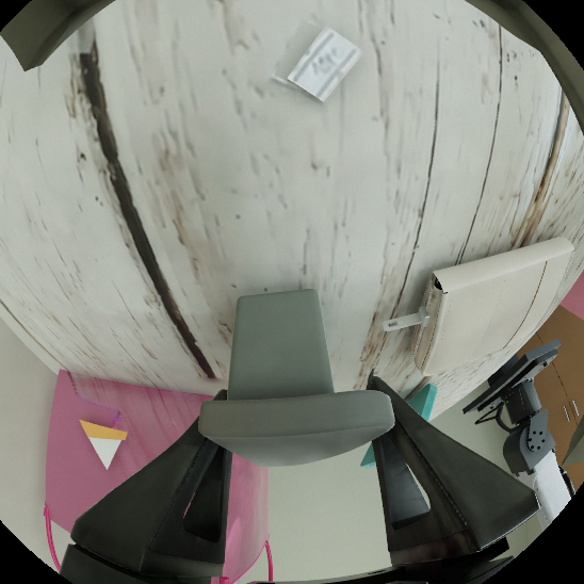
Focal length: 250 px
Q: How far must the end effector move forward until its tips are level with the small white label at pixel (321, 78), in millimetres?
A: 15 mm.
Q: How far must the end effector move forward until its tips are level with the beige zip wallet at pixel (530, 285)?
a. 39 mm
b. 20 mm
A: b
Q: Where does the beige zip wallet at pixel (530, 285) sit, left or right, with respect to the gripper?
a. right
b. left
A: a
